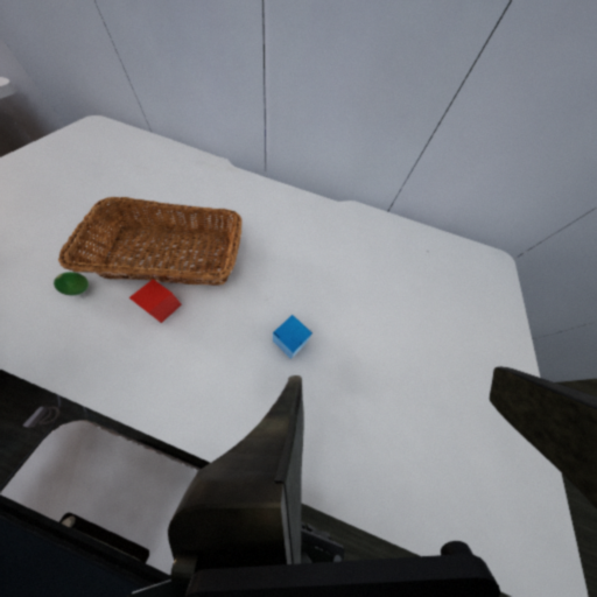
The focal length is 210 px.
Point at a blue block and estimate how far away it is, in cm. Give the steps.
Pixel: (294, 335)
Opposite edges: (279, 347), (303, 324)
Size in the image = sqrt((303 - 279)**2 + (347 - 324)**2) = 33 px
Actual size ~ 6.0 cm
Distance = focal length * actual size / size in the image = 210 * 6.0 / 33 = 38.2 cm
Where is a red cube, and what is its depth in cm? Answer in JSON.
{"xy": [166, 304], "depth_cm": 37.7}
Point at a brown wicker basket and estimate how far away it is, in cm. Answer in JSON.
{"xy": [121, 222], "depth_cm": 46.4}
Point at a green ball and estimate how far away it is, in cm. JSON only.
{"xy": [61, 282], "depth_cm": 36.6}
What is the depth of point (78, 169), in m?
0.562
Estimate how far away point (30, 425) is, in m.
0.860
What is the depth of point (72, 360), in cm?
34.8
